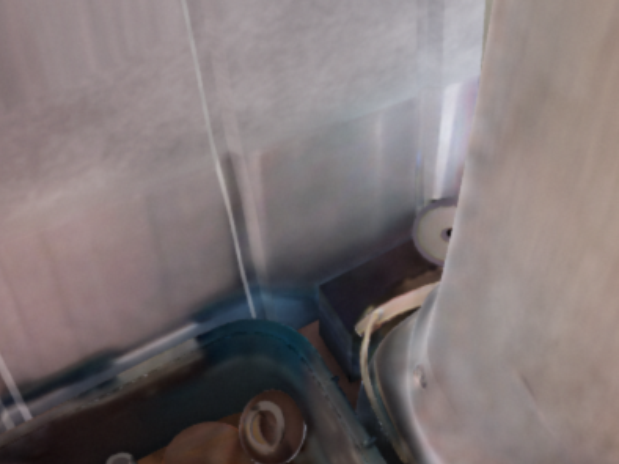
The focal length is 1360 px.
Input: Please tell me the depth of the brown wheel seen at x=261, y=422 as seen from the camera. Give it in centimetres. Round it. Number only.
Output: 125
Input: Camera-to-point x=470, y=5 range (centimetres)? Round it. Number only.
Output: 106
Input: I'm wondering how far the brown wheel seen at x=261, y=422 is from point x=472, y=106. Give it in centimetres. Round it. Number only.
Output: 34
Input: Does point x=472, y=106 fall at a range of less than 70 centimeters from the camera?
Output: No.
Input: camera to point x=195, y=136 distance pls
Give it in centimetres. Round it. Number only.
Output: 101
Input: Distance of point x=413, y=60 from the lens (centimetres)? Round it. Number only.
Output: 108
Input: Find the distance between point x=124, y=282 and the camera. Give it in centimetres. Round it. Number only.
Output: 112
